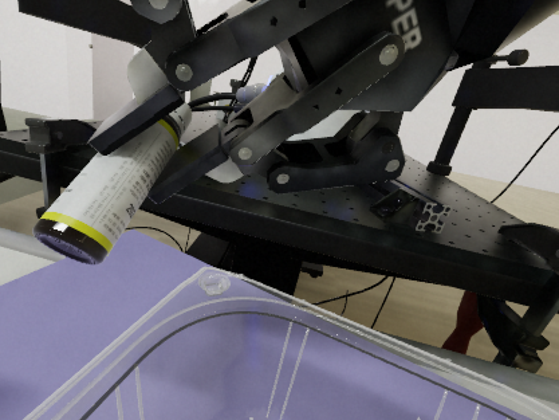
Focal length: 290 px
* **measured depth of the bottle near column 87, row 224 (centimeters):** 8
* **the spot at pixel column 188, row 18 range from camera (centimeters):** 8
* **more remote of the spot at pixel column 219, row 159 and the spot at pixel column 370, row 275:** spot at pixel column 370, row 275
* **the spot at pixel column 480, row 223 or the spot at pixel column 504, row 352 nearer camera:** spot at pixel column 504, row 352
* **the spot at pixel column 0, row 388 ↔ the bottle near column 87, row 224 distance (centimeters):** 11
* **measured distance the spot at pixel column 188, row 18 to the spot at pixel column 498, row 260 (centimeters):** 31
